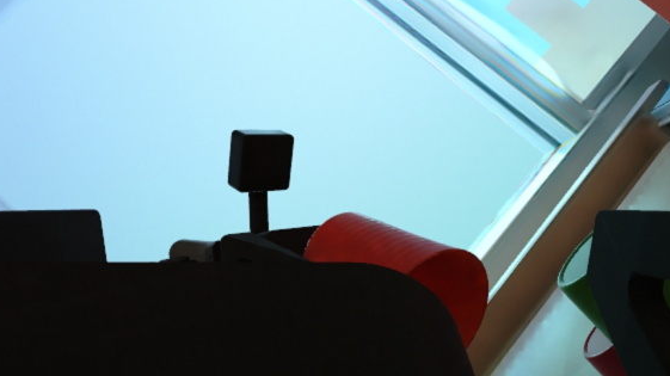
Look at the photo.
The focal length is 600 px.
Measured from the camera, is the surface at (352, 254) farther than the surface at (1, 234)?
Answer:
yes
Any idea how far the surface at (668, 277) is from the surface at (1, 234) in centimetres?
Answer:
9 cm
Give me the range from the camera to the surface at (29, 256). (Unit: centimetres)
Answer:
8 cm
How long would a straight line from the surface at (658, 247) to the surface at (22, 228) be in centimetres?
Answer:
9 cm
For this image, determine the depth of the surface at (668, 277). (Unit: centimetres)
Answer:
9 cm
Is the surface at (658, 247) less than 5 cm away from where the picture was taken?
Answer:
no
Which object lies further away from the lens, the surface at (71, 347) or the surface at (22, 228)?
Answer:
the surface at (22, 228)
